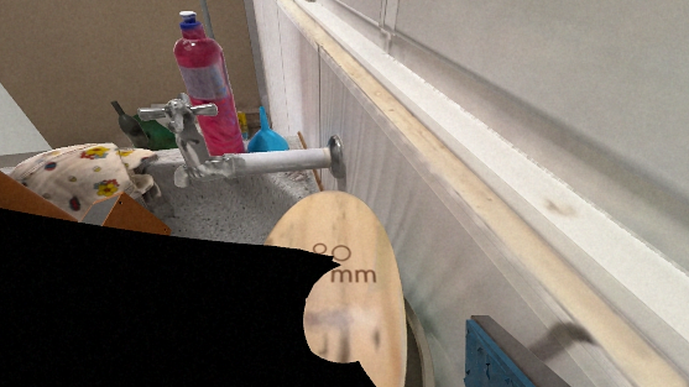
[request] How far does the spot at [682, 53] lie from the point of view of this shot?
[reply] approx. 7.9cm
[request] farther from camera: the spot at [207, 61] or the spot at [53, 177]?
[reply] the spot at [53, 177]
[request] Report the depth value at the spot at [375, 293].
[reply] approx. 12.1cm
